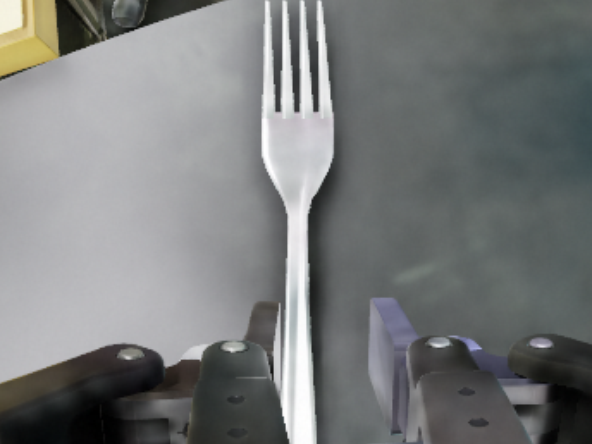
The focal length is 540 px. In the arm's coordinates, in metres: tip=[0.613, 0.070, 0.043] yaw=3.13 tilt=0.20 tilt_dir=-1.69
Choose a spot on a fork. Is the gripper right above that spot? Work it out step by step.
Fork: at (291, 135)
Spot straight below the gripper: (320, 323)
Error right in the image: about -0.010 m
Error up in the image: about 0.060 m
Image right, in the arm's axes = (cos(yaw), sin(yaw)) = (cos(3.13), sin(3.13)) = (-1.000, 0.012)
Image up, in the arm's axes = (-sin(yaw), cos(yaw)) = (-0.012, -1.000)
Move = error right * image right + error up * image up = -0.010 * (-1.000, 0.012) + 0.060 * (-0.012, -1.000) = (0.009, -0.060) m
Goal = tip + move = (0.613, 0.070) + (0.009, -0.060) = (0.622, 0.010) m
Length of the move = sqrt(0.009^2 + (-0.060)^2) = 0.061 m
Lined up (within 0.02 m)? 0.061 >= 0.02, so no
